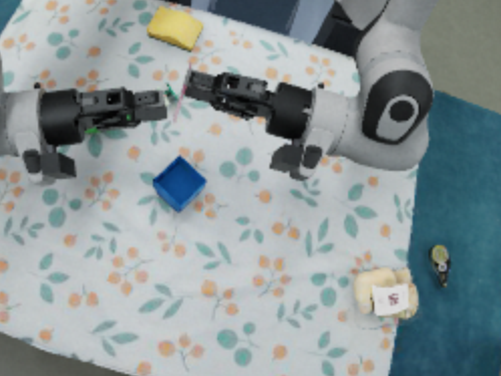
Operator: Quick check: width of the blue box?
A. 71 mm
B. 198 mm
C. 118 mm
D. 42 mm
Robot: A
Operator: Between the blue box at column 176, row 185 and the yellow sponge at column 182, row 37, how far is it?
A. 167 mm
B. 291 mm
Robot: B
